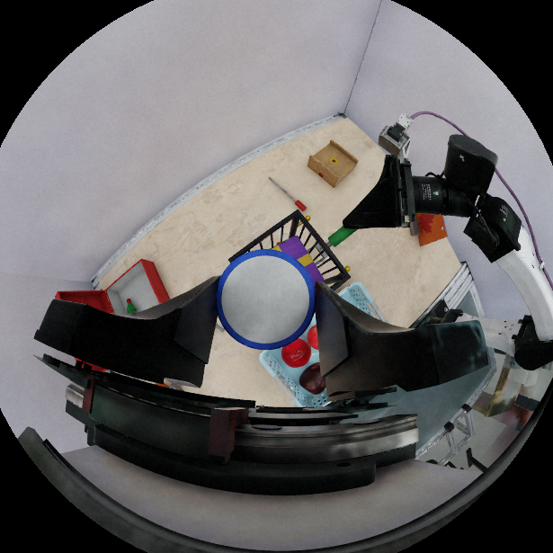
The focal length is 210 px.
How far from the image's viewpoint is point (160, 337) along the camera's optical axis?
70 mm

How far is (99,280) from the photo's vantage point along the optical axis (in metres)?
0.56

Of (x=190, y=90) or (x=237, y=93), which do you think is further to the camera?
(x=237, y=93)

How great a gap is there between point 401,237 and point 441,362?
65.0 centimetres

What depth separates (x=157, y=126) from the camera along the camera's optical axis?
0.31m

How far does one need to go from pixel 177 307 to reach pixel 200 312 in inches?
0.95

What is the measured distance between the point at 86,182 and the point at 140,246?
28.9 centimetres

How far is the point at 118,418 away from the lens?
0.91 inches

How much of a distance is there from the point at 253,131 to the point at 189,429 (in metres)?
0.68

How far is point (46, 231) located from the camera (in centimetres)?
27.2

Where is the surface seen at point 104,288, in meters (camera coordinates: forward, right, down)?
(0.543, -0.589, 0.039)

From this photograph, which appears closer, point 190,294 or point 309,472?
point 309,472

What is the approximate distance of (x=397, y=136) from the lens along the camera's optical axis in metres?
0.21

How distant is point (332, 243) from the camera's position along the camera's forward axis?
0.30 meters

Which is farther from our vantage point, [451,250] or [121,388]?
[451,250]

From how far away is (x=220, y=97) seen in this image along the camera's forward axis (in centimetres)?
34.1

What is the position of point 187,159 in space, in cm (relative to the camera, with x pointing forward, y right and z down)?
(46.8, -24.0, -31.8)
